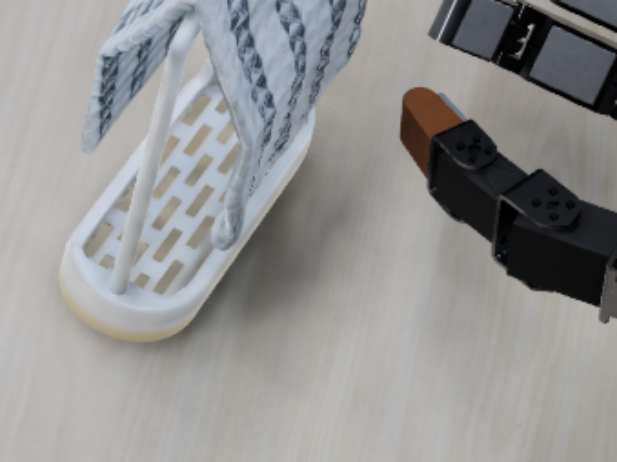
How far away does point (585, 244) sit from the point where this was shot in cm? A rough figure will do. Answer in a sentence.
The range from the camera to point (585, 244) is 117 centimetres.
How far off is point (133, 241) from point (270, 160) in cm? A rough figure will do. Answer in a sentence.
The segment joining point (270, 160) and point (133, 241) has a length of 7 centimetres.
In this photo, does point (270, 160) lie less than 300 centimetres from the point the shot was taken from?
Yes.
